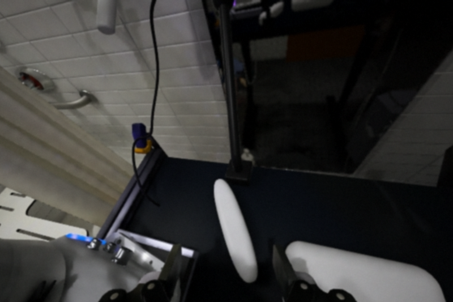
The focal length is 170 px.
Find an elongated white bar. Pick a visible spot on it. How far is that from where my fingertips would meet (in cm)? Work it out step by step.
Where the fingertips would meet: at (227, 245), depth ≈ 16.3 cm
Elongated white bar: at (240, 233), depth ≈ 27.8 cm
Ahead = object depth - fingertip depth = 27.8 - 16.3 = 11.5 cm
Right of the fingertips ≈ 2.2 cm
Down from the fingertips ≈ 3.7 cm
Straight-line distance = √(ahead² + right² + down²) = √(11.5² + 2.2² + 3.7²) = 12.3 cm
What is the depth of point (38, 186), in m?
0.619
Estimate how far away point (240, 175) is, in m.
0.346
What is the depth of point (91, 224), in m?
1.428
